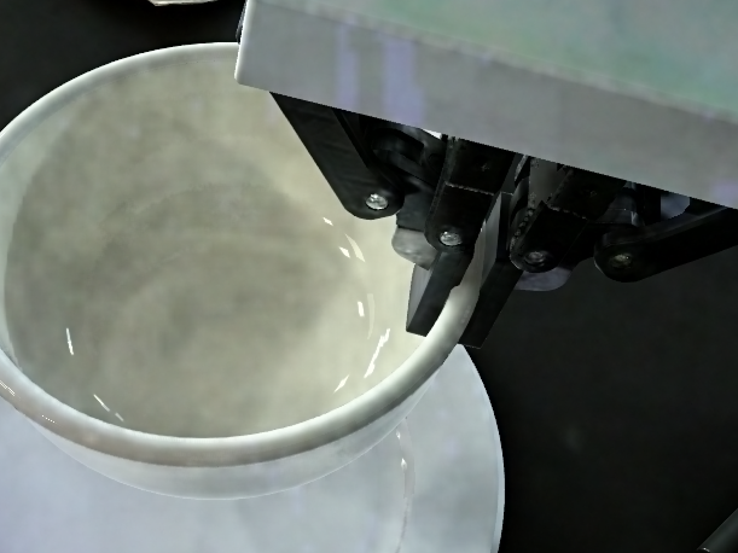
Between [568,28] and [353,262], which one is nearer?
[568,28]

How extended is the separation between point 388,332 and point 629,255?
0.09 metres

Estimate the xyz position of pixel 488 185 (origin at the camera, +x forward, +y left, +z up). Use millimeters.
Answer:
(253, -25, 19)

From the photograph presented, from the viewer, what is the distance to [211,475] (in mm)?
270

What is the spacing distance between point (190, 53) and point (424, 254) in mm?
97

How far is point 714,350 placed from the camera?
1.302 ft

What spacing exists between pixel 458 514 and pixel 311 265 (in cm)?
8.3

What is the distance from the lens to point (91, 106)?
0.33 meters

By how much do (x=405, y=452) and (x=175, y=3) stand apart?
0.20 m

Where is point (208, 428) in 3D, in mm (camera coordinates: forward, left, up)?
(331, 43, -41)

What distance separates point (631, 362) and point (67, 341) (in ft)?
0.58

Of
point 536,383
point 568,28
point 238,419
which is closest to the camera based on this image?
point 568,28

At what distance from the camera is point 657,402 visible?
1.263ft

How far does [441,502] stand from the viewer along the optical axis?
351mm

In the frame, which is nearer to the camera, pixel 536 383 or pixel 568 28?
pixel 568 28

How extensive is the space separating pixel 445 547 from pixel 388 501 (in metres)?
0.02

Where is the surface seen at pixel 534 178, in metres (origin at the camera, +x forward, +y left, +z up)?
(0.272, -0.037, 0.022)

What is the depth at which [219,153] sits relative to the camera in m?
0.36

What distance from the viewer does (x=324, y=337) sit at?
34.9 centimetres

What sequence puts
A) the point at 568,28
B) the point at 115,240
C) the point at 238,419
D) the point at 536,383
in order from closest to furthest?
the point at 568,28
the point at 238,419
the point at 115,240
the point at 536,383

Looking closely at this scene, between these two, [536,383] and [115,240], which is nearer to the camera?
[115,240]

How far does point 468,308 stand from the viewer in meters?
0.29

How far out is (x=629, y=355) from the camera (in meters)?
0.40
